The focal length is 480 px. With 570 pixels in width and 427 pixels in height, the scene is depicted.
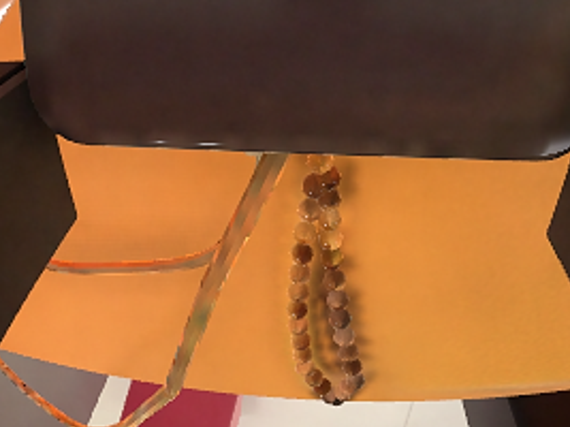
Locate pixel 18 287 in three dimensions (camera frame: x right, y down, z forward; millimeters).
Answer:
(-37, 11, 60)

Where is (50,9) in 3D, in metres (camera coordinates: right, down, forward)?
(-0.031, -0.025, 0.053)

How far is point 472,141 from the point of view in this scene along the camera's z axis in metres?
0.057

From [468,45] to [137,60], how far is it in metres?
0.040

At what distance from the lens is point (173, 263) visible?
0.123 meters

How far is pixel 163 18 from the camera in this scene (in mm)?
53

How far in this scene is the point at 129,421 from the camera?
12.4 centimetres

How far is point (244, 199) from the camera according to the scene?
2.82 inches

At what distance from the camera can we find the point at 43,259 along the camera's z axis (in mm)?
67

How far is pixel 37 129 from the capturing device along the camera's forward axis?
62 mm

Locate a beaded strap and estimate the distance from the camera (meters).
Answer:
[319,186], 0.116 meters

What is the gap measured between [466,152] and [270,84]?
0.086ft

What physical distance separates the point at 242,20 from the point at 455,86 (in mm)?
27

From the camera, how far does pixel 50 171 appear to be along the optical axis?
67 mm

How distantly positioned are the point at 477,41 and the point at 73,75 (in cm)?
5.1
